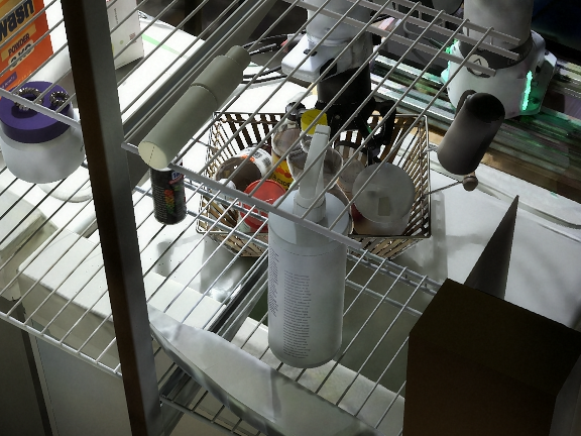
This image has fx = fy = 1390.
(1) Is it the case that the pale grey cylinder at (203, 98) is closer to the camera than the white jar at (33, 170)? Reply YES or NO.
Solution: YES
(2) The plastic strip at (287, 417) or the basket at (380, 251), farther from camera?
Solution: The basket
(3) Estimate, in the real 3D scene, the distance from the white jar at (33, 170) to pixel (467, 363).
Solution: 3ft
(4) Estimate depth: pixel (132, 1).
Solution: 7ft
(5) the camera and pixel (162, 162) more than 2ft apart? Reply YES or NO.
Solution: YES
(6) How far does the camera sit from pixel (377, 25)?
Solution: 9ft
